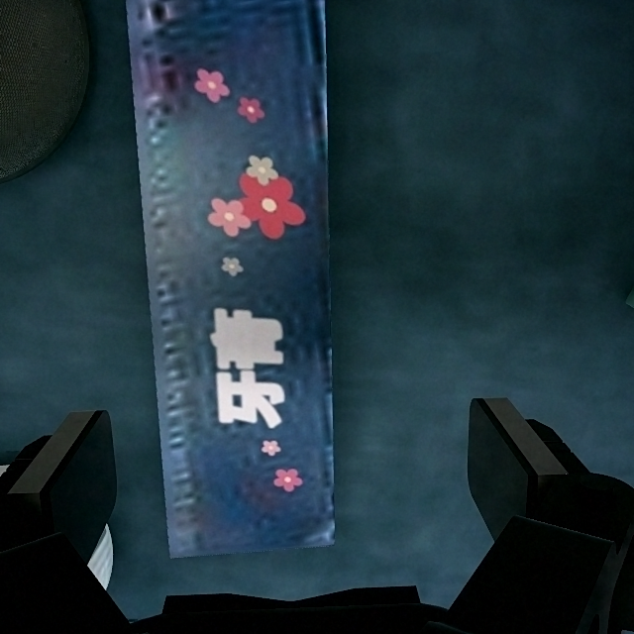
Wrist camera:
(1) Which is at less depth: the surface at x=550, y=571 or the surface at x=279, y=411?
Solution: the surface at x=550, y=571
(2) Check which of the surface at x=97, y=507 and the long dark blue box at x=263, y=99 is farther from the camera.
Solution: the long dark blue box at x=263, y=99
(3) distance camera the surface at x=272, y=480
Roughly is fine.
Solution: about 21 centimeters
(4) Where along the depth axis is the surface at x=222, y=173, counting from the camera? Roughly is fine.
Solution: about 19 centimeters
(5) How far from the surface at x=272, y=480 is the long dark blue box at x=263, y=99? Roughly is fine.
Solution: about 11 centimeters
